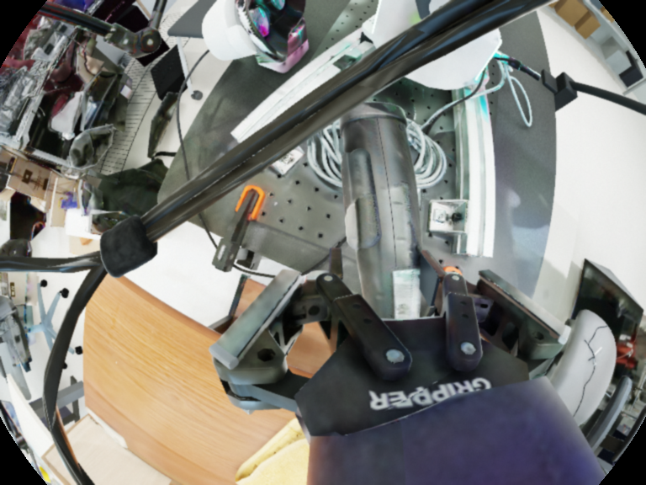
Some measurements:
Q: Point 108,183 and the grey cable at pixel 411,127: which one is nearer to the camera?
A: the grey cable at pixel 411,127
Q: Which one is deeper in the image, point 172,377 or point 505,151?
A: point 505,151
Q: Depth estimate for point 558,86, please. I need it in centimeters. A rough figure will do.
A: 29 cm
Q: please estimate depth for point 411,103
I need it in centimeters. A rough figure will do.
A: 30 cm
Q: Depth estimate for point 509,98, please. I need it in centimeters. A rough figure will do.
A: 31 cm
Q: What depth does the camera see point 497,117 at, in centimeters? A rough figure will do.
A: 31 cm
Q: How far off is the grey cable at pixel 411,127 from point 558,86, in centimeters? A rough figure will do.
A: 43 cm
